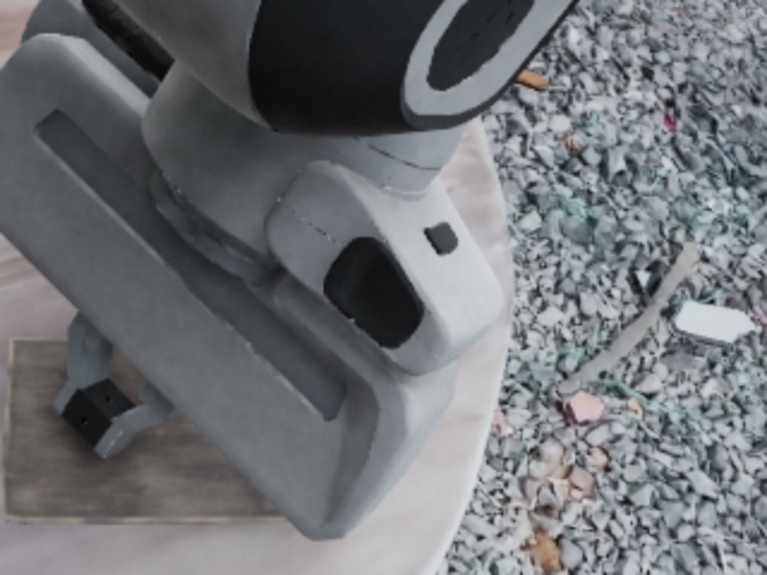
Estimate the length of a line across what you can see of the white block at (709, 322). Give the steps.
Real span ≈ 8.4 cm
Edge pixels: (676, 315), (751, 332)
Span in the image = √((751 - 676)² + (332 - 315)²) = 77 px
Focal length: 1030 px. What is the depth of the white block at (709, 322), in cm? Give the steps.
Depth = focal length × real span / span in the image = 1030 × 8.4 / 77 = 112.4 cm
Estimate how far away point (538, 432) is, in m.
1.083
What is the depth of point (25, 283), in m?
0.426
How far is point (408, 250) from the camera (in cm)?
29.5
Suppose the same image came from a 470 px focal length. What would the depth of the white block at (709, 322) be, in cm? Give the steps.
Depth = focal length × real span / span in the image = 470 × 8.4 / 77 = 51.3 cm
